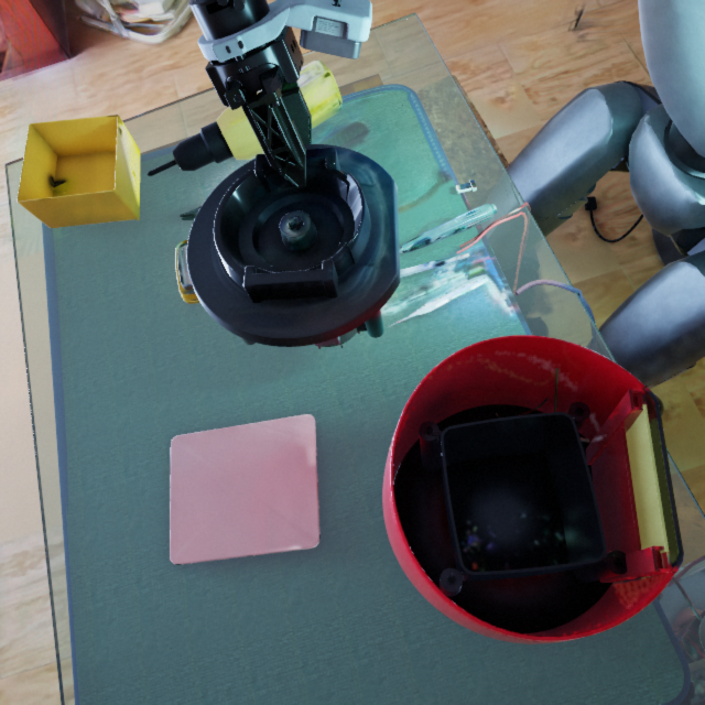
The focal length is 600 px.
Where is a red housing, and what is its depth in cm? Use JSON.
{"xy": [527, 367], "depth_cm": 45.1}
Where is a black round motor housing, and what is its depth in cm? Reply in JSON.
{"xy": [260, 247], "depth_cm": 46.6}
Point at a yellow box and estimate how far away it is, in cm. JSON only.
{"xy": [95, 172], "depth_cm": 74.8}
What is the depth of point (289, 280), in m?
0.415
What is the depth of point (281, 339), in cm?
42.7
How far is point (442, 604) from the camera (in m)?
0.362
